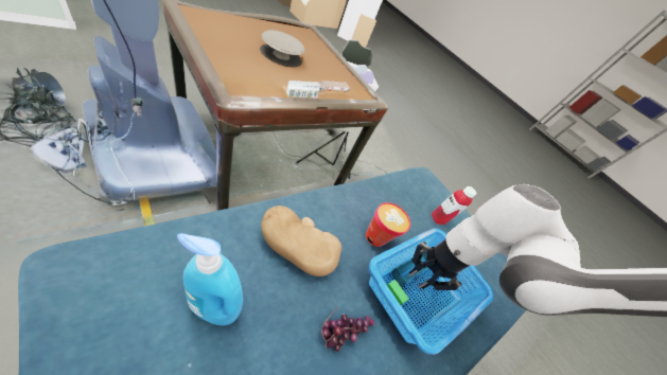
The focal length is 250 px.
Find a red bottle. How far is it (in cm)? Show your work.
Location: (459, 199)
Endpoints: (435, 222), (466, 194)
Size in the image = √((466 - 435)² + (222 - 194)²) = 42 px
Physical size ≈ 15.8 cm
Distance from the camera = focal length · physical size / size in the image = 250 · 15.8 / 42 = 94.0 cm
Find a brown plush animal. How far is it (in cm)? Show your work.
Location: (309, 247)
Endpoints: (264, 215), (337, 265)
Size in the image = √((337 - 264)² + (265 - 215)²) = 88 px
Physical size ≈ 23.9 cm
Distance from the camera = focal length · physical size / size in the image = 250 · 23.9 / 88 = 67.9 cm
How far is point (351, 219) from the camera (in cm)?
88.4
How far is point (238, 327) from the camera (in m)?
0.579
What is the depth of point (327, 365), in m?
0.594
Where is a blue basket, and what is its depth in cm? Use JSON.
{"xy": [453, 311], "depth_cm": 75.7}
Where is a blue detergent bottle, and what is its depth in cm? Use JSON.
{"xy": [220, 300], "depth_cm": 49.5}
